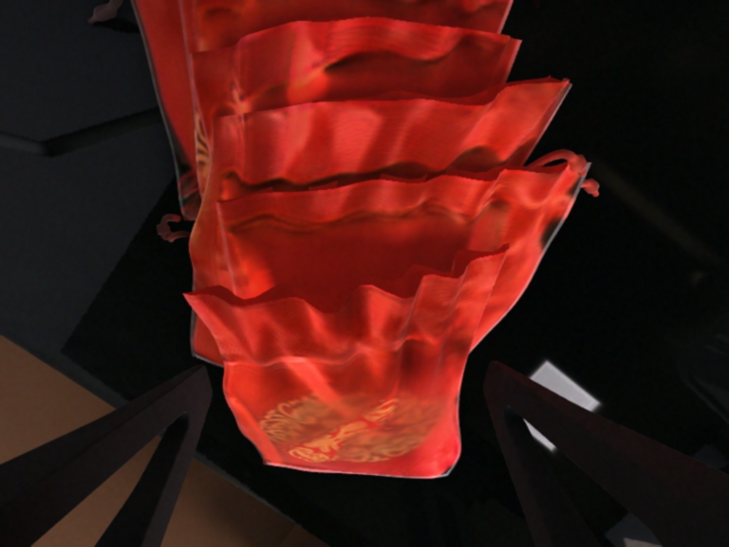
distance camera the red drawstring pouch seen at (311, 398)
[a] 5 inches [b] 8 inches [c] 16 inches
a
Camera distance of the surface at (661, 129)?
[a] 3 inches [b] 8 inches [c] 2 inches [d] 5 inches
d
I want to know how far the surface at (214, 198) is from the camera.
4 inches
